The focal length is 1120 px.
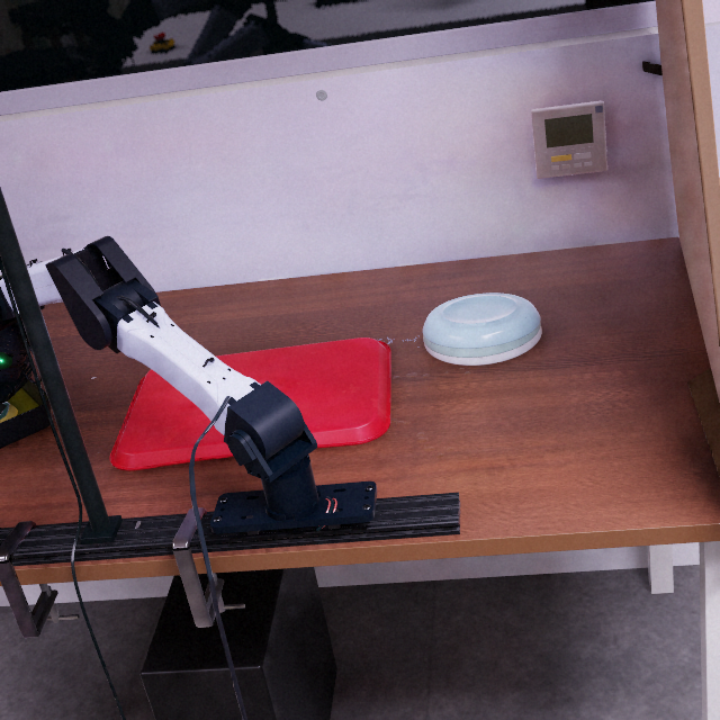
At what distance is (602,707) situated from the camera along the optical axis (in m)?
2.026

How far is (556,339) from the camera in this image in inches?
67.52

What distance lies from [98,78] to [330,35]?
421mm

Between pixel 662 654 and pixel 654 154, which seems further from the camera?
pixel 662 654

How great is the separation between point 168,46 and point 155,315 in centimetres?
73.9

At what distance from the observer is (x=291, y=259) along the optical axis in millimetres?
2059

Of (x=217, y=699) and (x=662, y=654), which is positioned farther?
(x=662, y=654)

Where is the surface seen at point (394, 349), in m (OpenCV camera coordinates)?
(0.054, -0.017, 1.770)

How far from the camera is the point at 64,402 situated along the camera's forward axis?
1320mm

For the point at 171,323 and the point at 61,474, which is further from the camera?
the point at 61,474

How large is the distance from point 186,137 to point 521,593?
1.140m

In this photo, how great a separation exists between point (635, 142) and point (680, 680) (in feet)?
3.196

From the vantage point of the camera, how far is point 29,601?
254.5 centimetres

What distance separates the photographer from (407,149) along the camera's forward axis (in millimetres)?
1934

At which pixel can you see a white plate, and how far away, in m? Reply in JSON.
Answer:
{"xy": [462, 360], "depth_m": 1.687}

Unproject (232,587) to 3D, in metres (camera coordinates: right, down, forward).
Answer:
(-0.208, 0.371, 1.824)

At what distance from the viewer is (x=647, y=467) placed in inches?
54.88

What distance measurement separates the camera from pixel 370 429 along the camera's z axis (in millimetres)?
1551
